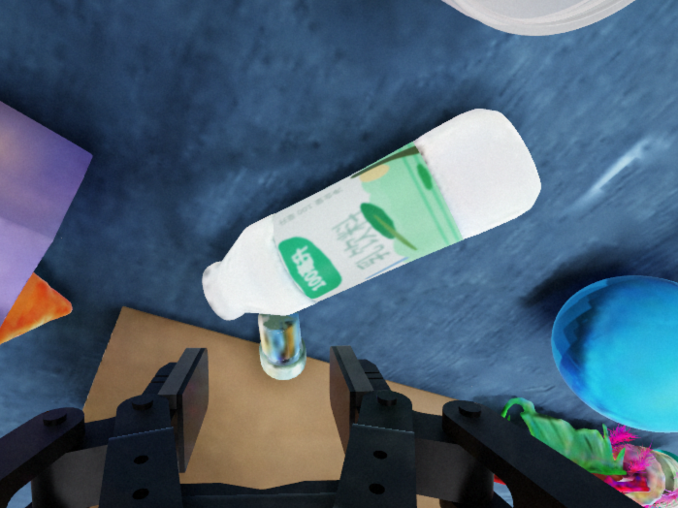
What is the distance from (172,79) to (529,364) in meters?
0.240

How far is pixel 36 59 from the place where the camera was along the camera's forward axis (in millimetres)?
117

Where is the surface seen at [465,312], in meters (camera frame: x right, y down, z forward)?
(0.062, 0.029, 0.223)

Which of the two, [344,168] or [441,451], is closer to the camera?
[441,451]

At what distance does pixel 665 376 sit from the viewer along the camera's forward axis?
0.172 m

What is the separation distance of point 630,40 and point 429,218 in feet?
0.272

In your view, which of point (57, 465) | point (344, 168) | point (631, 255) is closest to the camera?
point (57, 465)

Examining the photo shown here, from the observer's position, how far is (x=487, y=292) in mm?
214

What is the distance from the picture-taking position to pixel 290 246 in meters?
0.140

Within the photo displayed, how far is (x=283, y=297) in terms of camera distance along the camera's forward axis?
0.146 metres

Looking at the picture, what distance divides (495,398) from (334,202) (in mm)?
208

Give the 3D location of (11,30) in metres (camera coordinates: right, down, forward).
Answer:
(-0.096, -0.066, 0.111)

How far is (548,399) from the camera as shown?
11.53 inches

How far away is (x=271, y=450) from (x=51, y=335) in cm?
12.7

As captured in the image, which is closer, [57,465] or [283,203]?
[57,465]

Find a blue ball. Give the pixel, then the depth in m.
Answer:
(663, 335), 0.174 m

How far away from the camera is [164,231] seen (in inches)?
6.58

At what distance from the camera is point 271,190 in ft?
0.525
